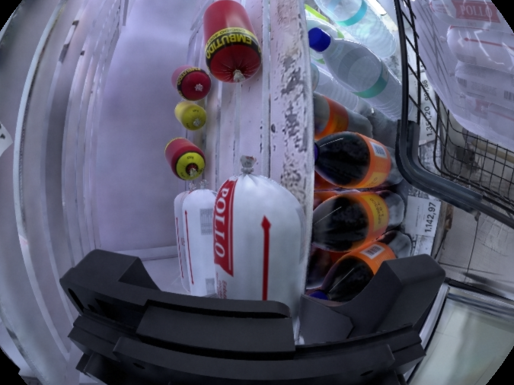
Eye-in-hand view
What's the remaining forward stroke to the water bottle at [381, 94]?
=> About 210 millimeters, forward only.
what sideways move puts the gripper in line with the red sausage at [234, 62]?
=> I'd say 25 millimeters left.
Give the distance from the end effector fingertips to the black wire shopping cart at [445, 194].
=> About 173 millimeters from the black wire shopping cart at [445, 194].
Gripper-to-yellow sausage at [183, 108] alignment offset, please.
=> Adjust 137 millimeters left and 148 millimeters up.
Along the line the hand is pointing, how far ahead of the fingertips does the yellow sausage at [183, 108] lie?
=> 256 millimeters ahead.
